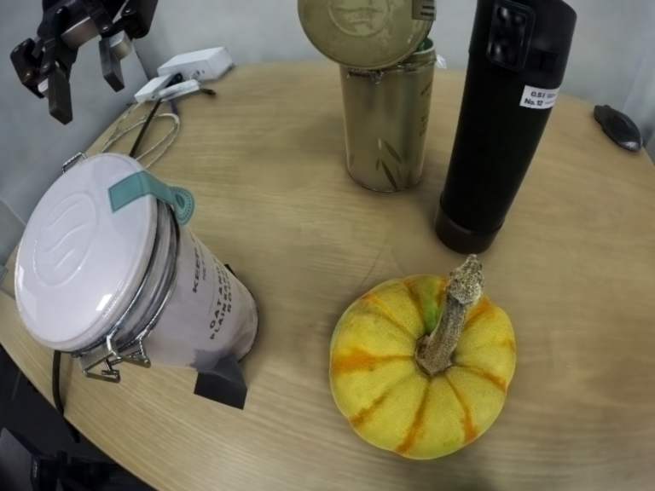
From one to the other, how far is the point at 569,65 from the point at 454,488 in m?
0.811

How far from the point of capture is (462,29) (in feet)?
1.631

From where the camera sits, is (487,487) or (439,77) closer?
(487,487)

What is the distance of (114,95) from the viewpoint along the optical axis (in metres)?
0.565

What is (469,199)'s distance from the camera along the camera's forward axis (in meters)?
0.216

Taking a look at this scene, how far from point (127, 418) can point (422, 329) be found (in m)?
0.268

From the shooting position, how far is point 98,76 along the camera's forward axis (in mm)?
498

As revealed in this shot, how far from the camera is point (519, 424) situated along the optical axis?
0.176 metres

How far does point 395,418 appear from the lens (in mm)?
143

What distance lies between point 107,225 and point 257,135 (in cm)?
35.7

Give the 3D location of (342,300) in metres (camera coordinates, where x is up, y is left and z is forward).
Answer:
(-0.047, -0.013, 0.259)

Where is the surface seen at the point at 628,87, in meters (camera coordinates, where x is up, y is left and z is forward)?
(0.390, -0.742, 0.408)

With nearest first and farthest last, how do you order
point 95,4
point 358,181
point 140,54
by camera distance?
point 95,4 < point 358,181 < point 140,54

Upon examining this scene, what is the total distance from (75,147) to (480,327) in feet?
2.602

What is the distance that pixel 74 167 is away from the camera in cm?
11.1

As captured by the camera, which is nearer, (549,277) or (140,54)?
(549,277)

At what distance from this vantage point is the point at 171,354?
14.0cm
